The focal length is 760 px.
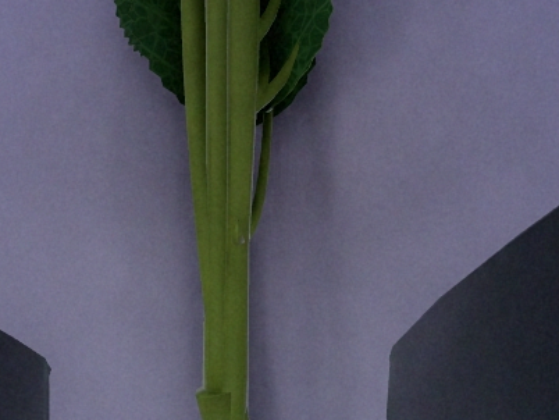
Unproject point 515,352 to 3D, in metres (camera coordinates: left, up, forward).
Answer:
(-0.013, -0.008, 0.042)

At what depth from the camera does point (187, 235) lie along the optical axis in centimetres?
13.6

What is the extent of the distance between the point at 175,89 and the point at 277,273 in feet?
0.119

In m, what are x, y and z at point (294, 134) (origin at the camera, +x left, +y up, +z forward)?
(-0.003, 0.013, 0.133)

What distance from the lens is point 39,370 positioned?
0.074 metres

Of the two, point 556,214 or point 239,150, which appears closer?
point 556,214

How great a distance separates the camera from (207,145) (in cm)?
11.3

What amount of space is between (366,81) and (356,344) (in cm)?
4.5

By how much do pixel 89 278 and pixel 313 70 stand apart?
5.5 centimetres

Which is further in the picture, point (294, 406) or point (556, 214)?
point (294, 406)

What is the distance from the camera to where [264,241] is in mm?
134

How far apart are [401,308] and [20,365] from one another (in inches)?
3.05

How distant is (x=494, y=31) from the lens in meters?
0.129

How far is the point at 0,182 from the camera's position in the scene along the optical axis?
0.141 metres

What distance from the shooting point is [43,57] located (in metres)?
0.142

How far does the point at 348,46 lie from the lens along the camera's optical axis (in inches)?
5.18

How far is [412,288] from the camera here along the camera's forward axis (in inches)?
5.16

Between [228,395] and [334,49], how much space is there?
6.1cm

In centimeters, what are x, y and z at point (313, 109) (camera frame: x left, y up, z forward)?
(-0.6, 1.7, 13.3)

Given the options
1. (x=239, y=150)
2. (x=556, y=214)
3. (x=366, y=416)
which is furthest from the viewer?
(x=366, y=416)

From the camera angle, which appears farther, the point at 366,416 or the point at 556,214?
the point at 366,416

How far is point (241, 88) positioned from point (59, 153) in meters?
0.047

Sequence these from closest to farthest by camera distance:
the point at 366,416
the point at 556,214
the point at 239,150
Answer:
the point at 556,214
the point at 239,150
the point at 366,416
